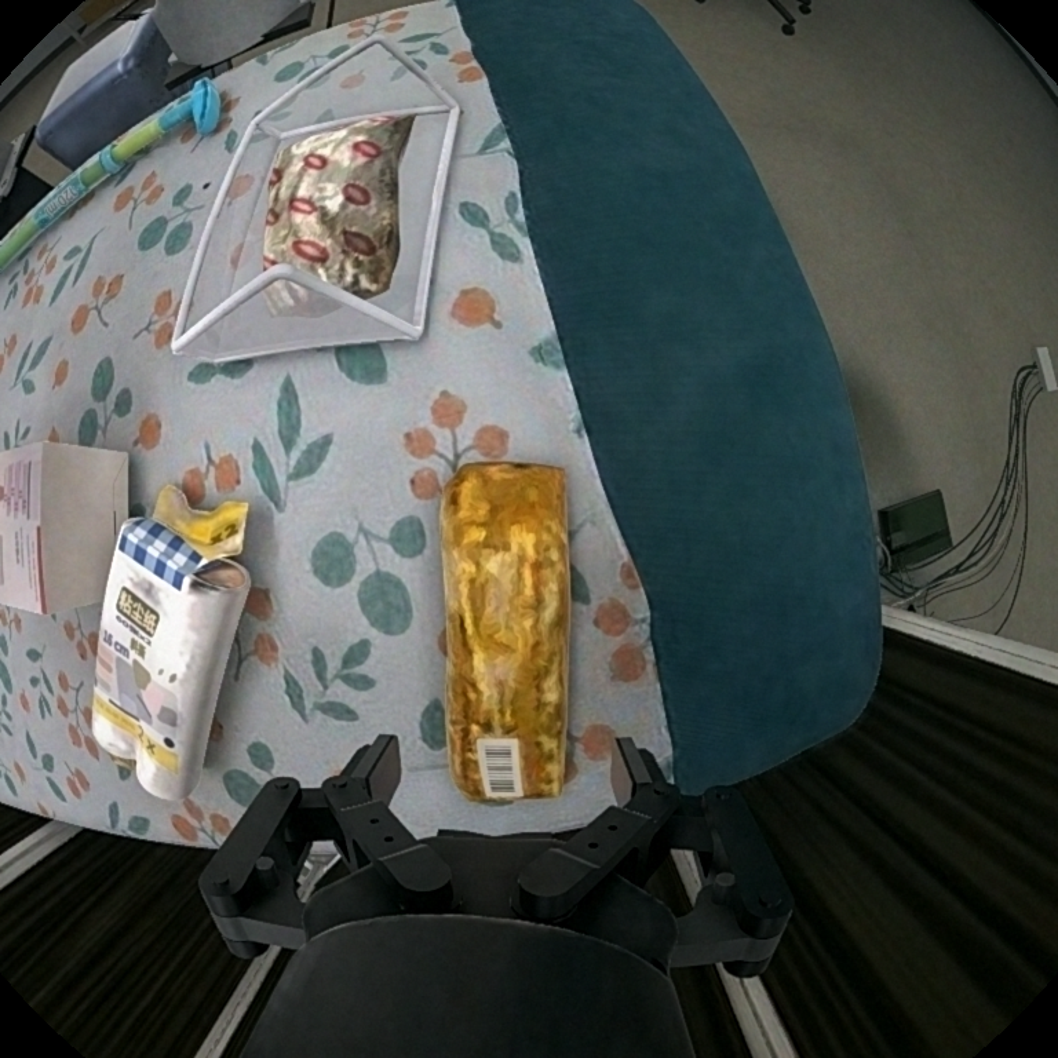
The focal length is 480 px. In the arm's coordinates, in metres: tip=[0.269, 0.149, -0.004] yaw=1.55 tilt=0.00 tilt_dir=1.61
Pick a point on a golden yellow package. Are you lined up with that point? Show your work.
Golden yellow package: at (492, 591)
Where the gripper would land: (509, 704)
Offset right in the image ~ -0.008 m
Offset up in the image ~ 0.059 m
Image right, in the arm's axes = (cos(yaw), sin(yaw)) = (cos(1.55), sin(1.55)) = (0.021, 1.000)
Image up, in the arm's axes = (-sin(yaw), cos(yaw)) = (-1.000, 0.021)
Move = offset right * image right + offset up * image up = -0.008 * (0.021, 1.000) + 0.059 * (-1.000, 0.021) = (-0.059, -0.007) m
Target = tip + move = (0.269, 0.149) + (-0.059, -0.007) = (0.210, 0.142) m
Distance to move = sqrt((-0.059)**2 + (-0.007)**2) = 0.059 m
Lined up (within 0.02 m)? 0.059 >= 0.02, so no
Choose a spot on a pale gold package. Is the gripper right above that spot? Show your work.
Pale gold package: at (356, 188)
Where the gripper would land: (509, 704)
Offset right in the image ~ -0.093 m
Offset up in the image ~ 0.289 m
Image right, in the arm's axes = (cos(yaw), sin(yaw)) = (cos(1.55), sin(1.55)) = (0.021, 1.000)
Image up, in the arm's axes = (-sin(yaw), cos(yaw)) = (-1.000, 0.021)
Move = offset right * image right + offset up * image up = -0.093 * (0.021, 1.000) + 0.289 * (-1.000, 0.021) = (-0.291, -0.087) m
Target = tip + move = (0.269, 0.149) + (-0.291, -0.087) = (-0.022, 0.062) m
Distance to move = sqrt((-0.291)**2 + (-0.087)**2) = 0.304 m
Lined up (within 0.02 m)? 0.304 >= 0.02, so no
